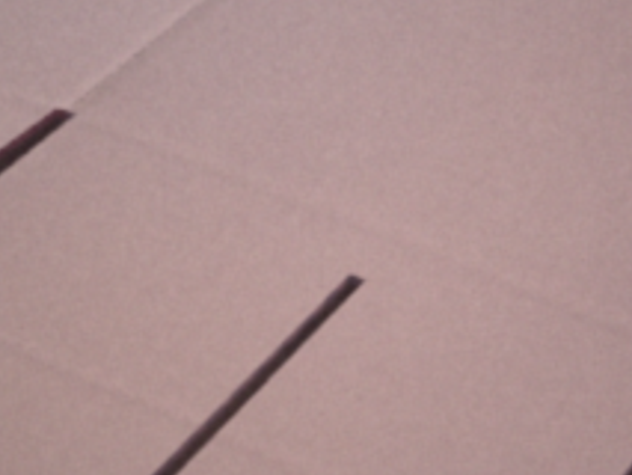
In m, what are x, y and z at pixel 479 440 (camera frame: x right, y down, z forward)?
(0.019, 0.024, 0.331)

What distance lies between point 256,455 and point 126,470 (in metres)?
0.015

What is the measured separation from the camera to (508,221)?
1.209 ft

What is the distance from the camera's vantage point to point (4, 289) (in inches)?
13.63

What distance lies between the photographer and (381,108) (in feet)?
1.274

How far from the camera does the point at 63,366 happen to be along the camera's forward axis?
1.098 feet

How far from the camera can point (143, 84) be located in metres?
0.388

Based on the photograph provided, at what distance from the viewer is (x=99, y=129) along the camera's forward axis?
0.378 metres

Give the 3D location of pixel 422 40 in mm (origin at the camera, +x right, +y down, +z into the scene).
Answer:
(15, -28, 404)

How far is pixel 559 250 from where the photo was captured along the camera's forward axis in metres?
0.364

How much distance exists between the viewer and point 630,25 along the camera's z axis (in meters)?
0.413

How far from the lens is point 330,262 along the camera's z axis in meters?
0.357

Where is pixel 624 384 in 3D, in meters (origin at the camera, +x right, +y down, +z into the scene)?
(0.038, 0.018, 0.343)
